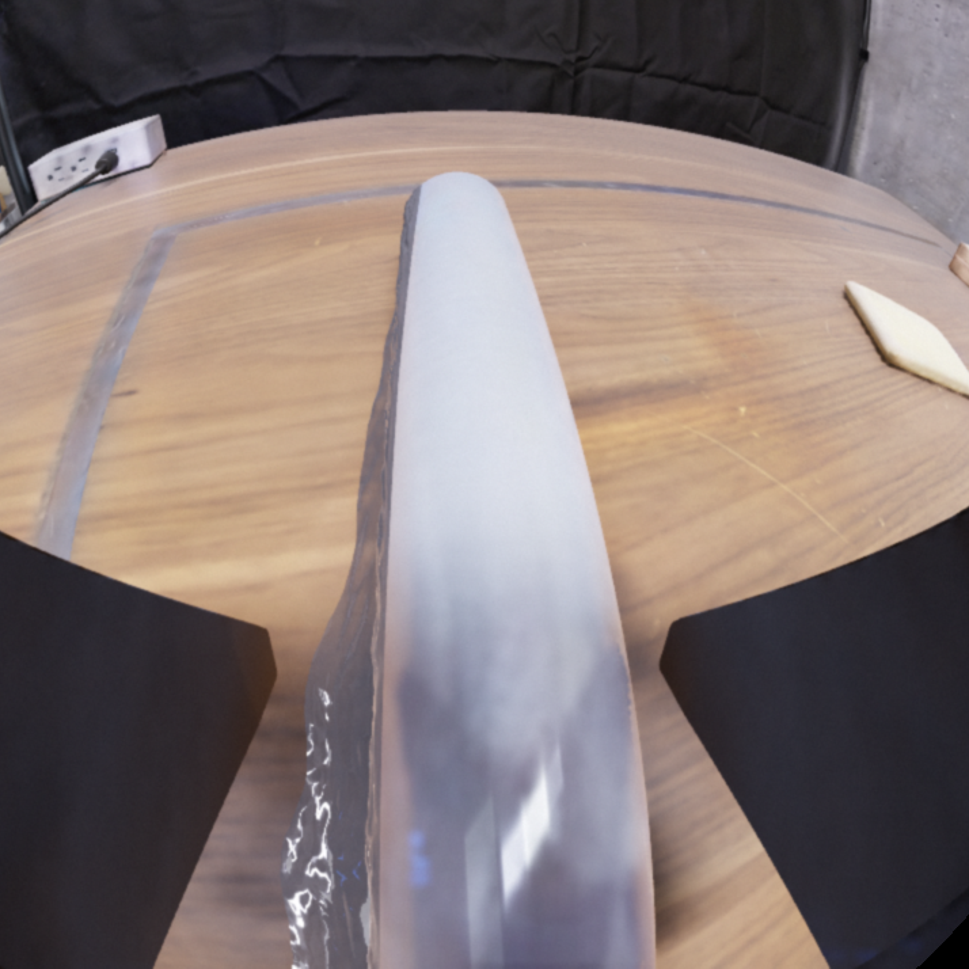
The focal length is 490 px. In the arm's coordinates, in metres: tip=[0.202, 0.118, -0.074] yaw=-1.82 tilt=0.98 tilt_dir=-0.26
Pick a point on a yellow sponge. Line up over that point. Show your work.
Yellow sponge: at (903, 329)
Spot straight below the gripper: (466, 679)
Gap right in the image ≈ 0.284 m
Gap up in the image ≈ 0.158 m
Image right, in the arm's axes = (cos(yaw), sin(yaw)) = (cos(-1.82), sin(-1.82)) = (-0.247, -0.969)
Image up, in the arm's axes = (-sin(yaw), cos(yaw)) = (0.969, -0.247)
Move = gap right × image right + gap up × image up = 0.284 × (-0.247, -0.969) + 0.158 × (0.969, -0.247) = (0.083, -0.314) m
Goal = tip + move = (0.202, 0.118) + (0.083, -0.314) = (0.285, -0.196) m
Length of the move = √(0.083² + (-0.314)²) = 0.325 m
Already lined up (within 0.02 m)? 0.325 ≥ 0.02, so no
